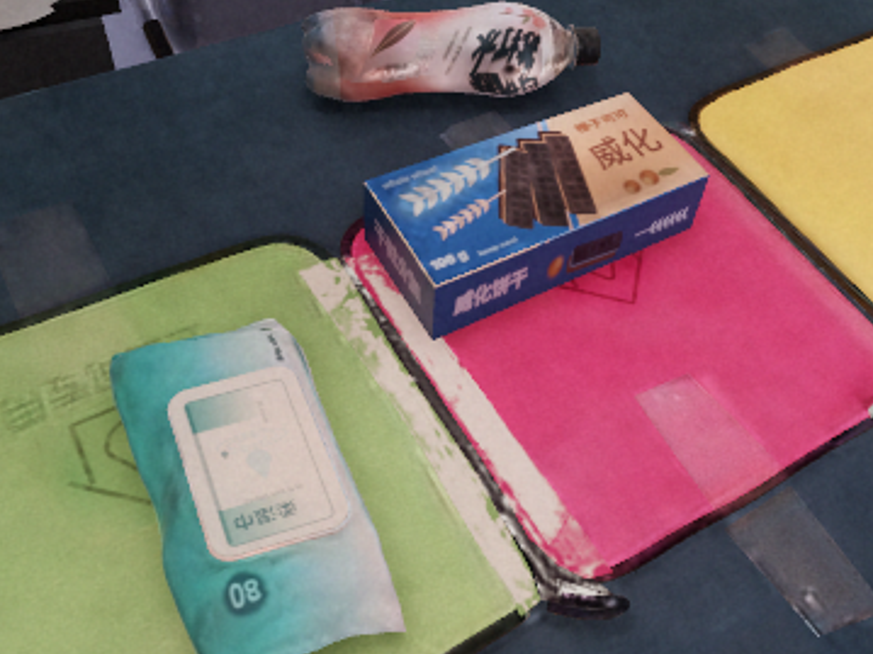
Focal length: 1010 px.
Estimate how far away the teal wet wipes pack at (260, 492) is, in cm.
47.7
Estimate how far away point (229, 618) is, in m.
0.457
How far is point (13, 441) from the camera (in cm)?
53.6
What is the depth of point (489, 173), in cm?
63.9
